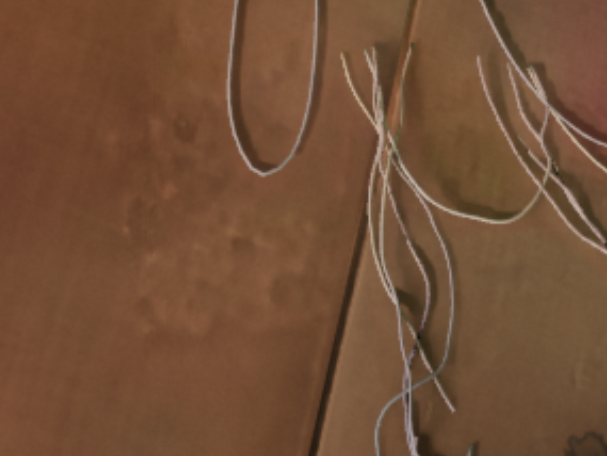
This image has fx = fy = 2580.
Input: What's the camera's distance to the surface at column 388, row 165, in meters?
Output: 1.13
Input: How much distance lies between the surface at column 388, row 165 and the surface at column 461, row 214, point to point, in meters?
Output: 0.04
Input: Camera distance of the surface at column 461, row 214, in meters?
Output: 1.14
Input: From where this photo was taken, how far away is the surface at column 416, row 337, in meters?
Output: 1.11
